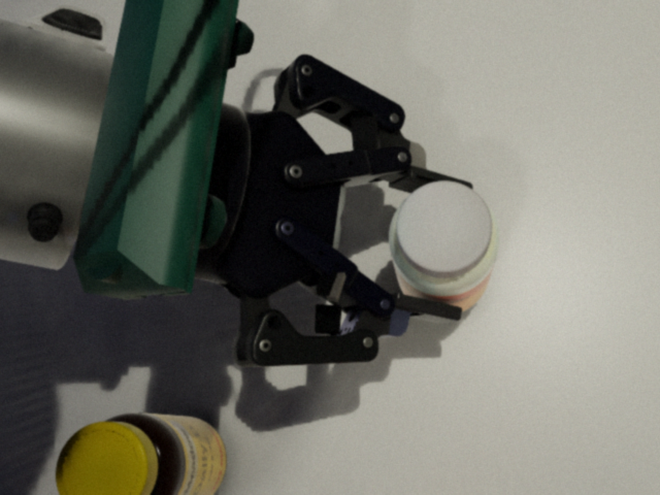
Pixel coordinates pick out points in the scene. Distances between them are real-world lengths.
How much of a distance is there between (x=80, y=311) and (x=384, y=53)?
0.775 ft

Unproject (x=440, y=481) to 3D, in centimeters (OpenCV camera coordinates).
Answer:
(5.8, 12.2, 39.6)

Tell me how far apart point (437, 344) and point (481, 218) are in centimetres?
10.9

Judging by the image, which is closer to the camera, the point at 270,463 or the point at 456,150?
the point at 270,463

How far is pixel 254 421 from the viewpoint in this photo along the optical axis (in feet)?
1.370

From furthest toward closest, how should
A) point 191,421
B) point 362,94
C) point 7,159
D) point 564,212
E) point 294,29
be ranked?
point 294,29, point 564,212, point 191,421, point 362,94, point 7,159

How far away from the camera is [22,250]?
0.278 m

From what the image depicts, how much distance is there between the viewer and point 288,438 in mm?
413

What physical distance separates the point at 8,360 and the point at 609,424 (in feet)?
1.106

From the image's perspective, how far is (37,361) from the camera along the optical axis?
443mm

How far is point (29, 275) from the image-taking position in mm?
457

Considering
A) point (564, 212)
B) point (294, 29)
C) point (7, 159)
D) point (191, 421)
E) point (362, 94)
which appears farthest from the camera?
point (294, 29)

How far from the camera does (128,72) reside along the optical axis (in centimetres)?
23.3

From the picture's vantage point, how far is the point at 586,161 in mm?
426

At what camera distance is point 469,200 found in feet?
1.081

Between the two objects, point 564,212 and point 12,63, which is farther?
point 564,212

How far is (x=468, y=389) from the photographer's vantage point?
40.5 cm

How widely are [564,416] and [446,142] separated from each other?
166 millimetres

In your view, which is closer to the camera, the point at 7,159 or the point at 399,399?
the point at 7,159

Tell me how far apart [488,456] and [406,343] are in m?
0.073

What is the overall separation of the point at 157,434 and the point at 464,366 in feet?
0.547

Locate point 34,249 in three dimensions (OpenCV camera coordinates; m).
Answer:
(-0.106, 0.001, 0.278)

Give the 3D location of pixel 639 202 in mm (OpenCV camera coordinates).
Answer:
(172, -25, 416)
